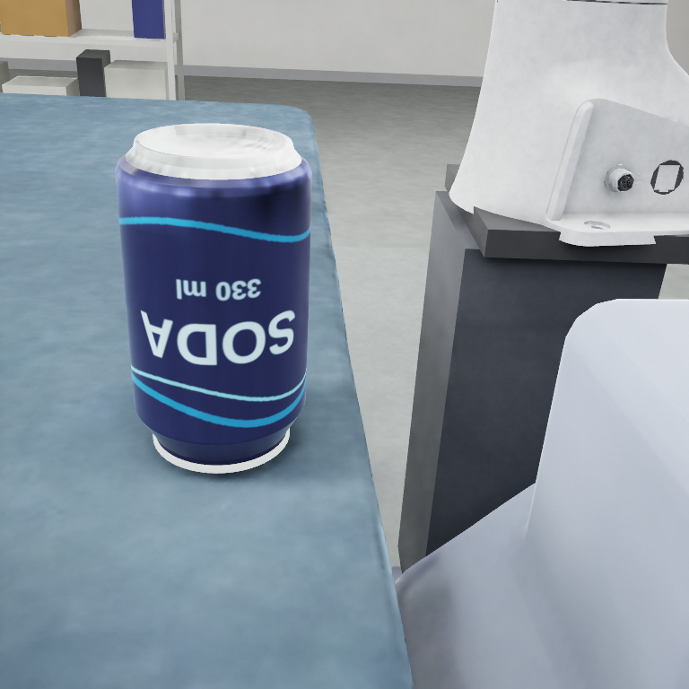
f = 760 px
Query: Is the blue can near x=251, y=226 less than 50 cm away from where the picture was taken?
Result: yes
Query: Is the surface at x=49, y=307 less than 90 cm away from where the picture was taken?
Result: yes
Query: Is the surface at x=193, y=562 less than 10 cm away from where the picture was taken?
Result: no
